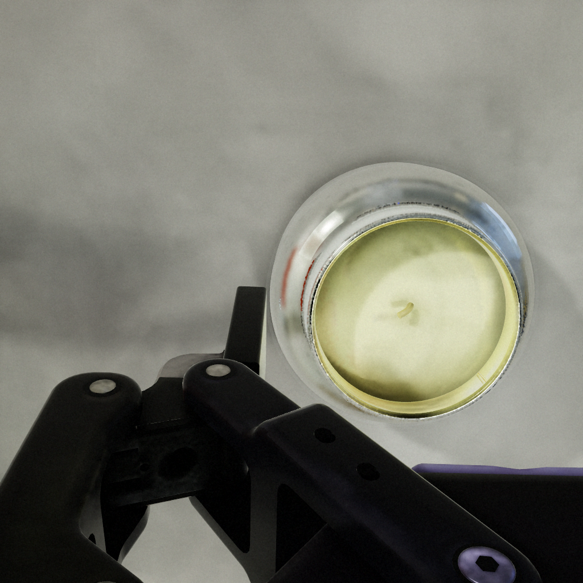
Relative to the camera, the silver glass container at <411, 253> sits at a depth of 19.5 cm.
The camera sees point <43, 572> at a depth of 7.5 cm.
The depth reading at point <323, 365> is 18.8 cm.
